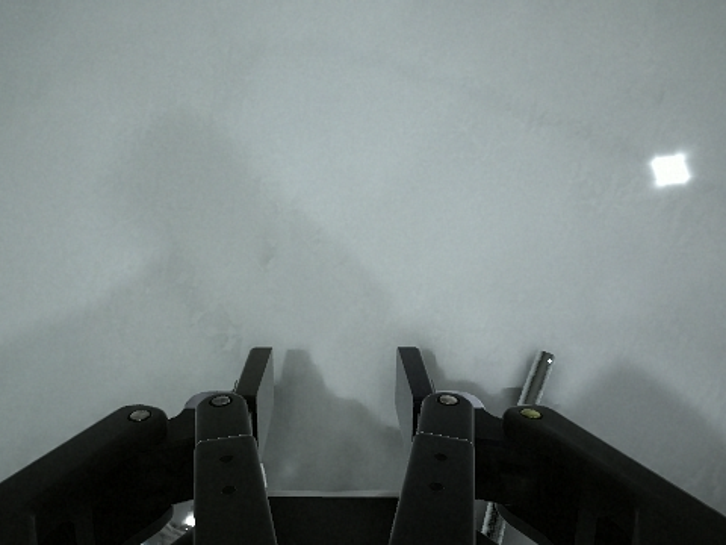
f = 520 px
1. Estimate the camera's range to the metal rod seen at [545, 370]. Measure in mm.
About 192 millimeters.
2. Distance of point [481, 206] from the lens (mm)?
About 223 millimeters.
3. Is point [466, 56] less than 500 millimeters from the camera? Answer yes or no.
Yes.
